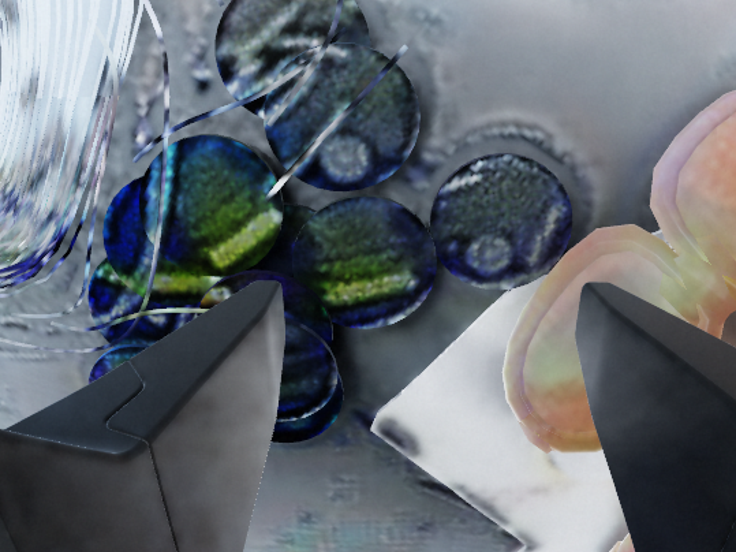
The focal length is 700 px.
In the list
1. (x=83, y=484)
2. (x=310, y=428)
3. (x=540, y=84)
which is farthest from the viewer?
(x=310, y=428)

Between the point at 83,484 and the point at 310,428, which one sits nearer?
the point at 83,484

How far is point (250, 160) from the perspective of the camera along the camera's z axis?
0.481 ft

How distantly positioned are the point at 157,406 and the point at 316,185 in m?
0.094

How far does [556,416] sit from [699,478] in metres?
0.087

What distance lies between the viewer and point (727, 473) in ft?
0.207

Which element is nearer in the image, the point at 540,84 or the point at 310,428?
the point at 540,84

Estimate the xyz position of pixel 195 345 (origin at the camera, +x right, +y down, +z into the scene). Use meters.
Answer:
(-0.020, 0.008, 0.079)

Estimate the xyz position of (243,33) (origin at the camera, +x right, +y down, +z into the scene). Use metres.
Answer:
(-0.026, -0.051, 0.139)

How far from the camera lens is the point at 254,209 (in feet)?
0.496

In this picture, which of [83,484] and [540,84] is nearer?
[83,484]

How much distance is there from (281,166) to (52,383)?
0.092m

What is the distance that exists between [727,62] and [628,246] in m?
0.050

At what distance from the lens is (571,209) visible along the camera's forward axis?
15.4cm

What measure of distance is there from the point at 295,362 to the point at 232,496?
0.280ft

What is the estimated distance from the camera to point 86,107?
143 millimetres

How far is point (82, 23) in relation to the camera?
0.134 m

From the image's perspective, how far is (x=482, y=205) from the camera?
15.4 centimetres

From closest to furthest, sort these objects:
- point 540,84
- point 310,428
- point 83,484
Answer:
point 83,484, point 540,84, point 310,428

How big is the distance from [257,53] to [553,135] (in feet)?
0.219

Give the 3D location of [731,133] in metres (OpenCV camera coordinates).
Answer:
(0.078, -0.031, 0.134)

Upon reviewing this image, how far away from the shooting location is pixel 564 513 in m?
0.195

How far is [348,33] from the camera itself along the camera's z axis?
5.48 inches
